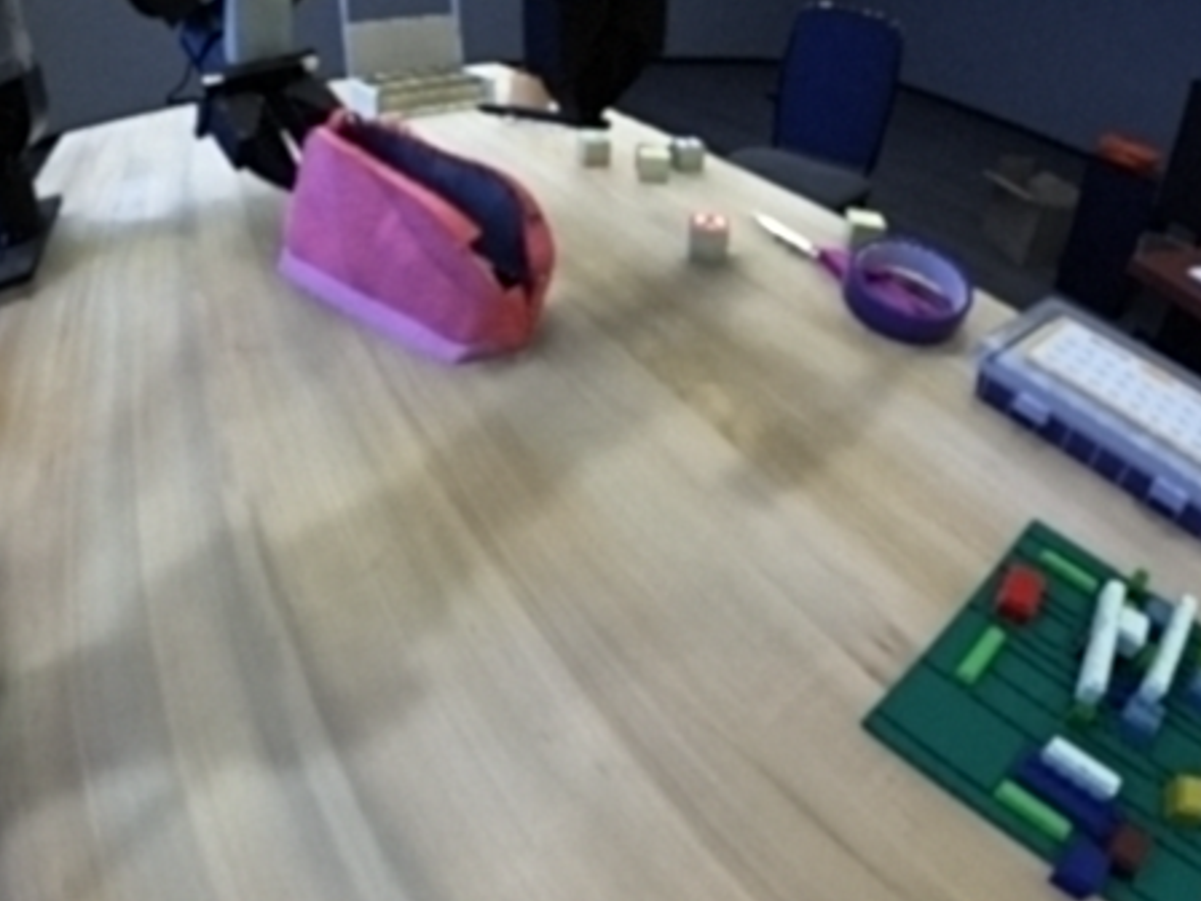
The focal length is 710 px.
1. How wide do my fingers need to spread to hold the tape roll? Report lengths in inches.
3.6 inches
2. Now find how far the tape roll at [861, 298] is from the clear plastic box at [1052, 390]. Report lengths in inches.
5.7 inches
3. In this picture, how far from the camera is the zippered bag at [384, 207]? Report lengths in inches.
14.4 inches
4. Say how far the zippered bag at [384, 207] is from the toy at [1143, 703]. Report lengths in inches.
17.3 inches
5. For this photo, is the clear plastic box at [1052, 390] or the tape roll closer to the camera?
the clear plastic box
